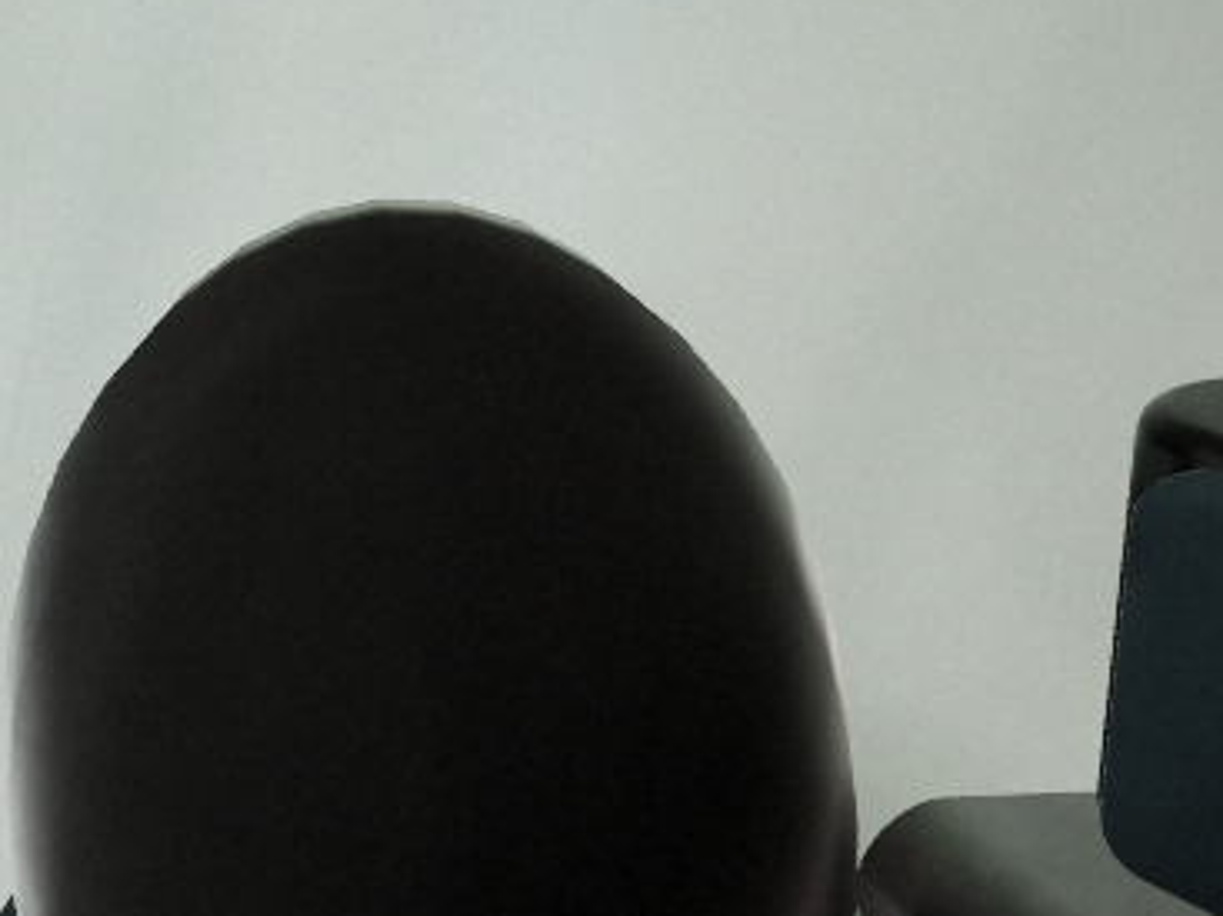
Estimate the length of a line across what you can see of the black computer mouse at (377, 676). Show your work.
Real size ≈ 6.3 cm
Edge pixels: (6, 676), (843, 676)
Size in pixels = 843 - 6 = 837 px
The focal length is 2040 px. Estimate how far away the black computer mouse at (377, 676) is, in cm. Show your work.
Distance from the camera = focal length · real size / size in pixels = 2040 · 6.3 / 837 = 15.4 cm
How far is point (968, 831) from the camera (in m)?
0.170
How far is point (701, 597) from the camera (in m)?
0.143
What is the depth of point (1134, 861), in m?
0.104
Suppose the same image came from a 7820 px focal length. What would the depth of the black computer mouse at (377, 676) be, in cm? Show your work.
Distance from the camera = focal length · real size / size in pixels = 7820 · 6.3 / 837 = 58.9 cm
